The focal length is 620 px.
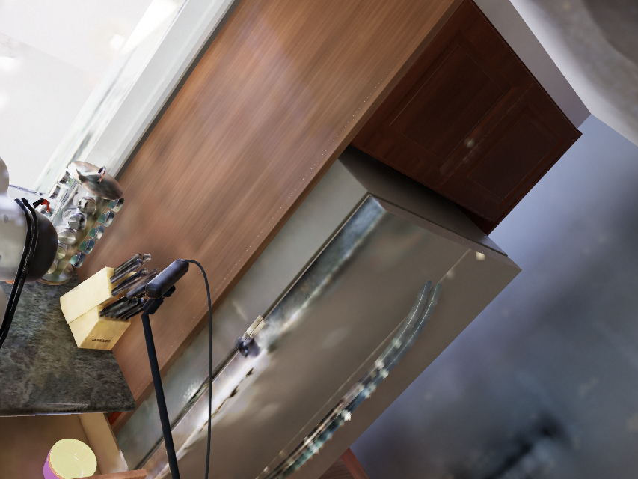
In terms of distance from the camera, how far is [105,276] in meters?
1.641

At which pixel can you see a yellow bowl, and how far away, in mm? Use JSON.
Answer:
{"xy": [66, 464], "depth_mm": 1556}

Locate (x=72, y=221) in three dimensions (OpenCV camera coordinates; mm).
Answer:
(-678, -48, 1690)

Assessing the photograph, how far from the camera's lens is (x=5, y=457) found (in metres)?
1.483

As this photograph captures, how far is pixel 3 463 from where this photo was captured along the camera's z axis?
1467mm

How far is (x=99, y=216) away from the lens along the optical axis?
1.750 meters

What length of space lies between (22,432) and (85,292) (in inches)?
15.09

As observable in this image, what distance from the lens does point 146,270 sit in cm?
158.9

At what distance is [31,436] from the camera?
5.168 ft

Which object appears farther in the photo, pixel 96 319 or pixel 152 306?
pixel 96 319

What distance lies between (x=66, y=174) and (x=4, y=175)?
88.0cm

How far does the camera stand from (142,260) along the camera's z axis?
62.51 inches

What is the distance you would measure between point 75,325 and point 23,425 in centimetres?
27.9

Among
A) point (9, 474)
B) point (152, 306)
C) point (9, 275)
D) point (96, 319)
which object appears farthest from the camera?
point (96, 319)

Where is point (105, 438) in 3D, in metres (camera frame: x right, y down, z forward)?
(-0.571, 0.530, 1.643)

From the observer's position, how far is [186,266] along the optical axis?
4.331 ft

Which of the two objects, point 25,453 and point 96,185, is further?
point 96,185

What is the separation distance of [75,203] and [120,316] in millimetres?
339
